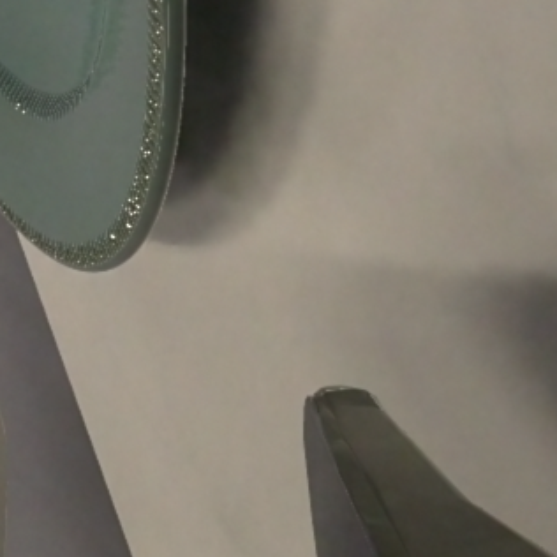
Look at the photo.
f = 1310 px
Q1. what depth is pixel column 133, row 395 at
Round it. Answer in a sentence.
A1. Measured from the camera, pixel column 133, row 395 is 0.33 meters away.

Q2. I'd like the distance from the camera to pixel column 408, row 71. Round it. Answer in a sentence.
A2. In camera coordinates, pixel column 408, row 71 has a depth of 0.16 meters.

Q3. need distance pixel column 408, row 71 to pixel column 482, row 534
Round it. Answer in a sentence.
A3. Taking depth into account, pixel column 408, row 71 and pixel column 482, row 534 are 0.07 meters apart.

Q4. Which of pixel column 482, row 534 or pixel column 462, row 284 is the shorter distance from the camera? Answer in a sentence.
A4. Between pixel column 482, row 534 and pixel column 462, row 284, the one that comes first in depth is pixel column 482, row 534.

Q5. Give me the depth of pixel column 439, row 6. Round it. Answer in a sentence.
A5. The distance between the lens and pixel column 439, row 6 is 0.15 meters.

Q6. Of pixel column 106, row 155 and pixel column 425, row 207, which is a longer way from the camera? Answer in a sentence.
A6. Of pixel column 106, row 155 and pixel column 425, row 207, the camera is farther from pixel column 106, row 155.

